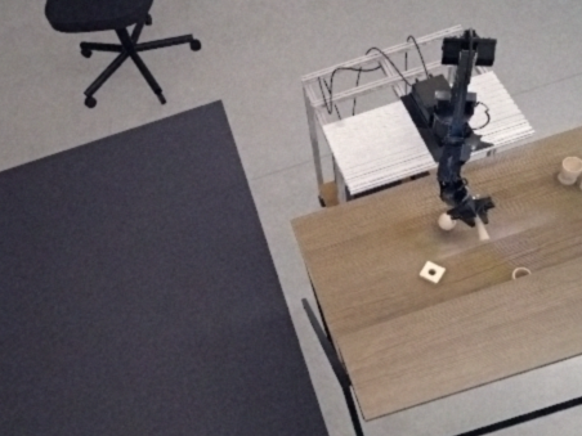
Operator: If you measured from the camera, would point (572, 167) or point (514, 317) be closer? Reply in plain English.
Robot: Point (514, 317) sits closer.
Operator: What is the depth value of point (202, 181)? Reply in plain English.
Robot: That's 2.6 m.
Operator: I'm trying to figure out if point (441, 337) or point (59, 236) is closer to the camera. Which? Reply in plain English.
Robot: Point (441, 337) is in front.
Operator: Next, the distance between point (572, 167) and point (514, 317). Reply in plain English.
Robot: approx 0.5 m
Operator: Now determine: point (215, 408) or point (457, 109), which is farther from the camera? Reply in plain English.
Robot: Probably point (215, 408).
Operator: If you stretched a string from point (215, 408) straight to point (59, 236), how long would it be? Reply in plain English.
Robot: approx 1.0 m
